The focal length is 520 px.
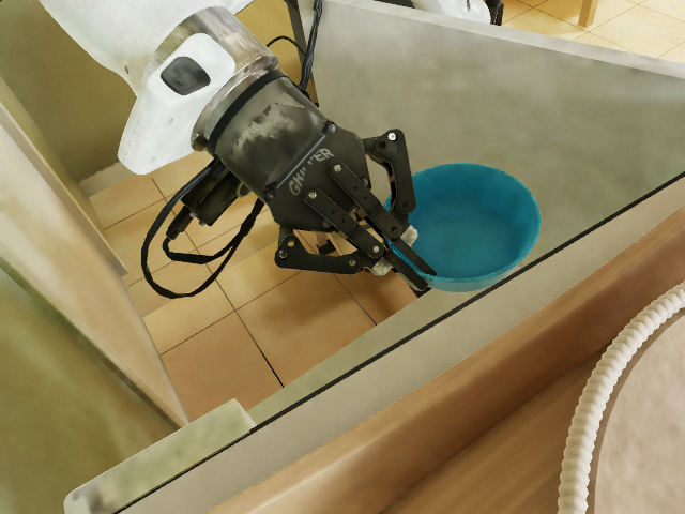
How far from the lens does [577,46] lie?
1.350 feet

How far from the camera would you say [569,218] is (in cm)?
52.8

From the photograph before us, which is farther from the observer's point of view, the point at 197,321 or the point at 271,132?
the point at 197,321

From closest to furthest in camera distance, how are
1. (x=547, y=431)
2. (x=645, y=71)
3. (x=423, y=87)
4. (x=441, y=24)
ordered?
(x=547, y=431), (x=645, y=71), (x=441, y=24), (x=423, y=87)

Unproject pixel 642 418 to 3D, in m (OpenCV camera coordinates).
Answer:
(0.107, 0.057, 0.185)

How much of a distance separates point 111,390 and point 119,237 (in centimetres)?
132.9

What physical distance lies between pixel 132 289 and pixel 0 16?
39.77 inches

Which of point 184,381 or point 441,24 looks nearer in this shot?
point 441,24

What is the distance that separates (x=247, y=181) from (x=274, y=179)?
0.022 m

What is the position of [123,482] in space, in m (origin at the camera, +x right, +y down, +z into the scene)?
(-0.104, 0.107, 0.247)

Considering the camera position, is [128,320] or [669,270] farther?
[128,320]

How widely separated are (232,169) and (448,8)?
57.1cm

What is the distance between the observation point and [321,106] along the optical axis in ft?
2.095

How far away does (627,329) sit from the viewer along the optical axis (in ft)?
0.617

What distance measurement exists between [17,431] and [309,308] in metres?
1.270

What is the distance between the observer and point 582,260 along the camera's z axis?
28.9cm

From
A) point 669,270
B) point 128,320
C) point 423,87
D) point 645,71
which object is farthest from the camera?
point 128,320

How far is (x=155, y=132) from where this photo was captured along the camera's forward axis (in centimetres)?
29.5

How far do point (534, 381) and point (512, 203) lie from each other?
0.206 meters

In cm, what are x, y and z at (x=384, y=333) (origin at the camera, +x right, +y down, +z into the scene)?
(5.1, 9.2, 62.2)

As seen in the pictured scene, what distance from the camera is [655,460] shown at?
0.605ft

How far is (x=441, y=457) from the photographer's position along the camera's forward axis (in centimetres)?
22.4

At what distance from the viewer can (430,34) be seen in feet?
1.544
